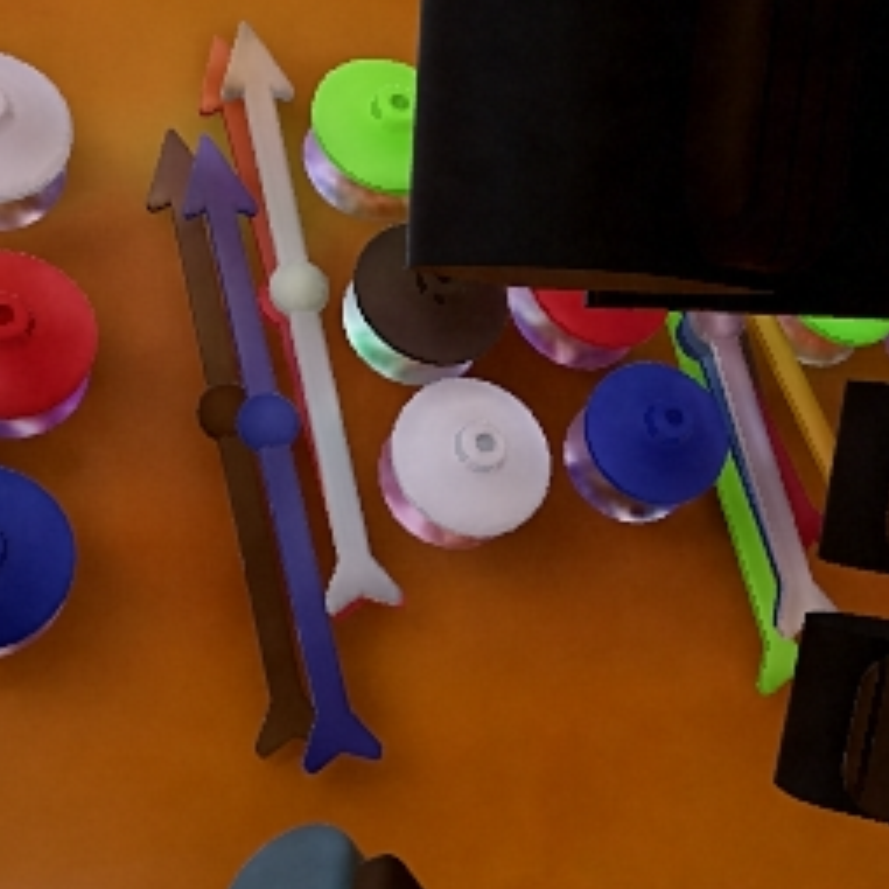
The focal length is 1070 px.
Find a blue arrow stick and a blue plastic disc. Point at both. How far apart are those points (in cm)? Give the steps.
Blue arrow stick: pixel (274, 435), depth ≈ 15.3 cm
Blue plastic disc: pixel (617, 442), depth ≈ 16.1 cm
Difference in the image plane ≈ 5.1 cm
Depth difference = 16.1 − 15.3 = 0.8 cm
Total distance = √(difference in the image plane² + depth difference²) = √(5.1² + 0.8²) = 5.2 cm
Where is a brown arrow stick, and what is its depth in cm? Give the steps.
Location: (194, 246)
Edges: (166, 133), (287, 741)
Apparent size = √((287 − 166)² + (741 − 133)²) = 620 px
True size ≈ 9.6 cm
Depth = focal length × true size ÷ apparent size = 1070 × 9.6 ÷ 620 = 16.6 cm
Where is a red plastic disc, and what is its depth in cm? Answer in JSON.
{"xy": [19, 306], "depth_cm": 14.0}
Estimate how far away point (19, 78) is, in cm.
15.3
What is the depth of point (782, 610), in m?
0.163
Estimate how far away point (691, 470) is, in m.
0.163
